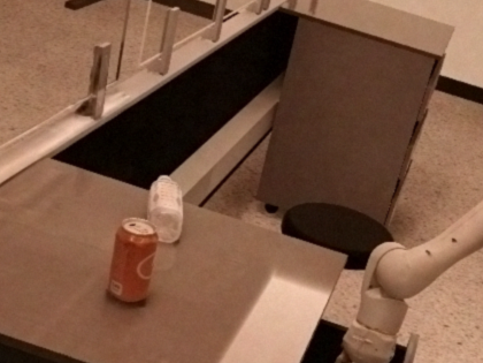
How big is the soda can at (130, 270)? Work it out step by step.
Actual span ~ 13.0 cm
Edges: (126, 300), (139, 219)
Span in pixels = sqrt((139 - 126)**2 + (300 - 219)**2) = 82 px
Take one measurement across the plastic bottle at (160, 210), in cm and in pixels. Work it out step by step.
Actual span ~ 6.2 cm
Edges: (147, 210), (182, 210)
Span in pixels = 182 - 147 = 35 px
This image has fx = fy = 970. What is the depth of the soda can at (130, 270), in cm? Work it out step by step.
Distance = focal length * actual span / span in pixels = 970 * 13.0 / 82 = 153.8 cm
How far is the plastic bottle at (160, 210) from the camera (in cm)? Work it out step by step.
Distance = focal length * actual span / span in pixels = 970 * 6.2 / 35 = 171.8 cm
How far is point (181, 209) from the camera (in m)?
1.760
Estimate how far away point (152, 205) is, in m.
1.745
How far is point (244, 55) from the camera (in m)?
3.412
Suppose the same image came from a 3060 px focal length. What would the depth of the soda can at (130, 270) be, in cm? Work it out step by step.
Distance = focal length * actual span / span in pixels = 3060 * 13.0 / 82 = 485.1 cm
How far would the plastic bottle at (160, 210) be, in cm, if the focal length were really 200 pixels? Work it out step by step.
Distance = focal length * actual span / span in pixels = 200 * 6.2 / 35 = 35.4 cm
